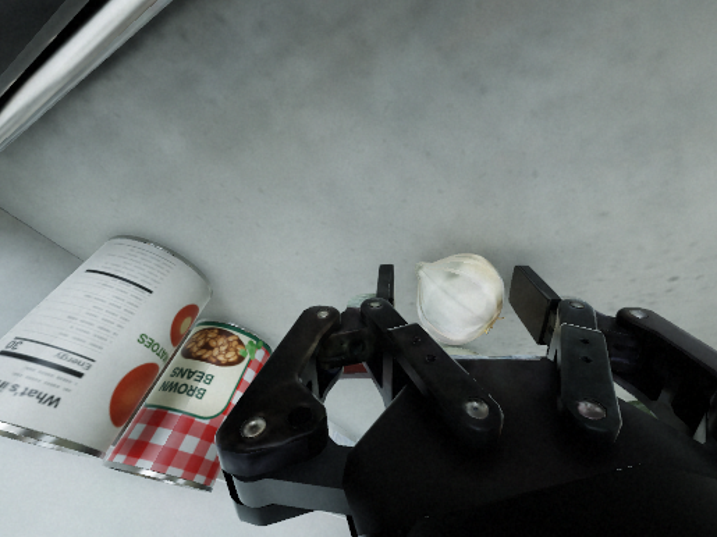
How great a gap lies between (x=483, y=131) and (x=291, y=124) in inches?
3.01

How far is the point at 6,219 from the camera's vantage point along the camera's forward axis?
238 mm

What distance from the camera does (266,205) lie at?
0.567 ft

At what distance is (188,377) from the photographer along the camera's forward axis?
25.9 centimetres

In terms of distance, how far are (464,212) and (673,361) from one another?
0.296 ft

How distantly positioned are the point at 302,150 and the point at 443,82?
65 mm

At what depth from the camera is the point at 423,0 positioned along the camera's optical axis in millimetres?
92

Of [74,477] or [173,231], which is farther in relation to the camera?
[74,477]

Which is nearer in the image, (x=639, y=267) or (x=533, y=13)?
(x=533, y=13)

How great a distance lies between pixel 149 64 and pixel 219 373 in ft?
0.692

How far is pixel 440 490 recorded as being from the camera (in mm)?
60

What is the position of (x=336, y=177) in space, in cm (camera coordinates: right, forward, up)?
(-0.9, 14.8, 4.2)

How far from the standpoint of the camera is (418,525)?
44 mm

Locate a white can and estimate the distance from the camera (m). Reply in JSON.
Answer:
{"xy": [91, 337], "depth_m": 0.184}

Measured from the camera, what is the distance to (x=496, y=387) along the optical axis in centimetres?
8.2

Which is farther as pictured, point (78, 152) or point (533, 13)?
point (78, 152)

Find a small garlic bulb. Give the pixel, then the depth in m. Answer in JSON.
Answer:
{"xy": [474, 308], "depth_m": 0.140}

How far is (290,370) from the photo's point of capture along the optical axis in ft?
0.297

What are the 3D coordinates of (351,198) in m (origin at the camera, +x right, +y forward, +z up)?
(-0.002, 0.154, 0.034)
